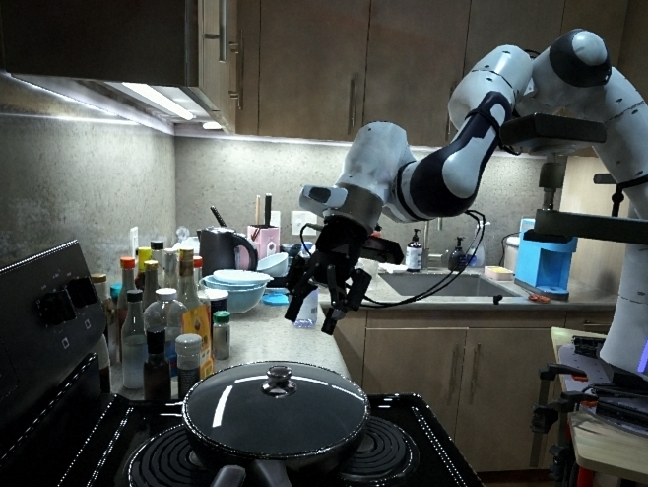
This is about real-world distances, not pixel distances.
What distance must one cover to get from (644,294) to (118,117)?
130.0 cm

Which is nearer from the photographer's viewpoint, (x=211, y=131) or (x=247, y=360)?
(x=247, y=360)

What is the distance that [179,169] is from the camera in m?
2.05

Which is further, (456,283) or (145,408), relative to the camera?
(456,283)

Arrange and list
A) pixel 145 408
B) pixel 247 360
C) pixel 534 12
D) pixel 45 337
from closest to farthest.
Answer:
pixel 45 337 < pixel 145 408 < pixel 247 360 < pixel 534 12

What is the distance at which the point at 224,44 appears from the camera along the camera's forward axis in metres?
0.73

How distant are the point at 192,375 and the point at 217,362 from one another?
0.754 feet

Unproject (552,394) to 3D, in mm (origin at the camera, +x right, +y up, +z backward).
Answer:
(960, -635, -1842)

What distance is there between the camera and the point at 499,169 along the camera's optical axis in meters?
2.29

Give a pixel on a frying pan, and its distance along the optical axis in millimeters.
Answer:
(285, 481), 470 millimeters

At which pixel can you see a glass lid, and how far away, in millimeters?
(306, 423), 576 millimeters

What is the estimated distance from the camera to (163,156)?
180.2 centimetres

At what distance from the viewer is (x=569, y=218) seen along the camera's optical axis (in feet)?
1.80

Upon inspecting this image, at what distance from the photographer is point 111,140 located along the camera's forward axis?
3.773ft

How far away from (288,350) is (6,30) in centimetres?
85.4

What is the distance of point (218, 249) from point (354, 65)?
90.8cm

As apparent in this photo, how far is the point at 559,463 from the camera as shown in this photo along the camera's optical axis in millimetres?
803

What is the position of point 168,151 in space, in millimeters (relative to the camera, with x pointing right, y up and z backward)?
(-660, 389, -1903)

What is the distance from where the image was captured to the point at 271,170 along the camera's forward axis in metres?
2.12
